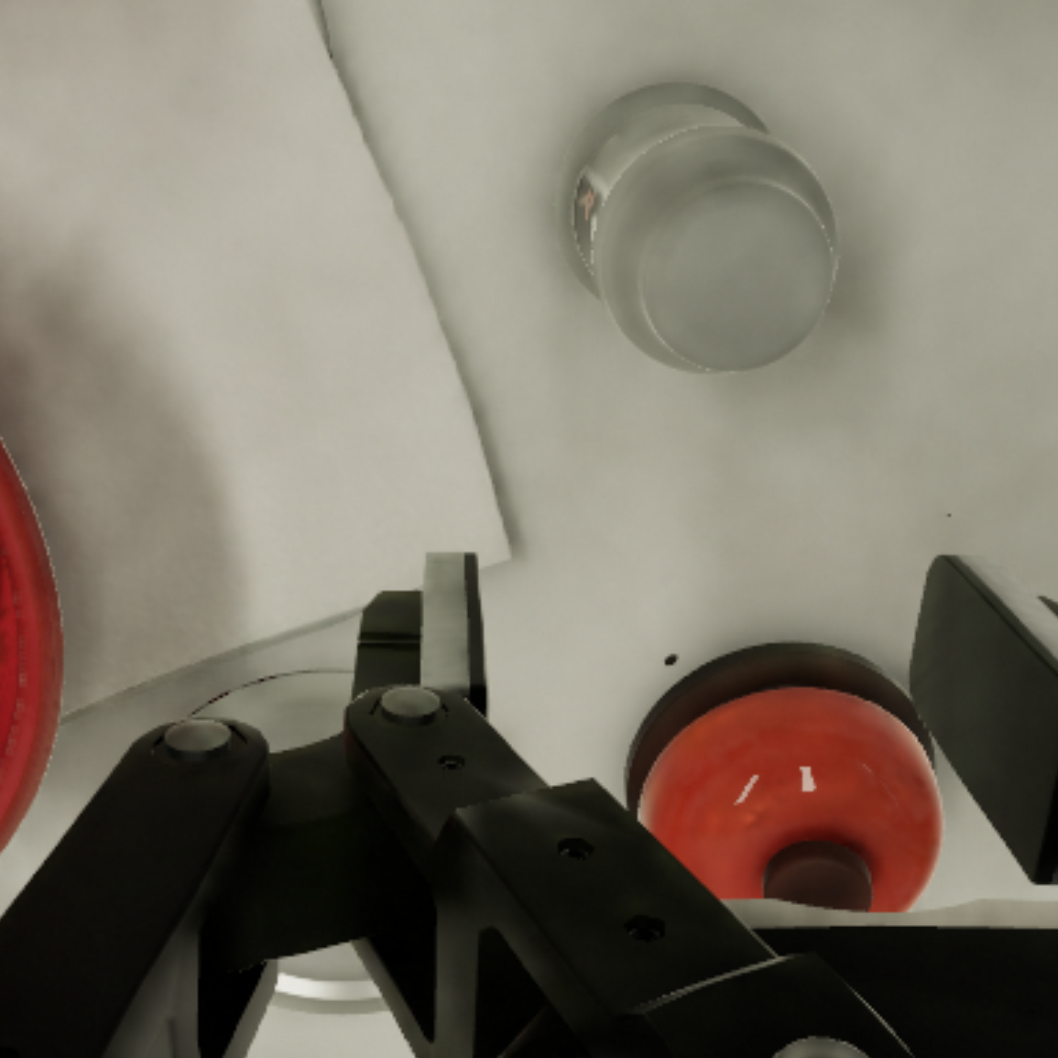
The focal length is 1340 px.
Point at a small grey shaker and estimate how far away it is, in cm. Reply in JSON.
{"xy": [735, 270], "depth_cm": 19.4}
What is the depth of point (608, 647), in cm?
30.1
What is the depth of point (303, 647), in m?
0.299
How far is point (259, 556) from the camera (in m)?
0.285
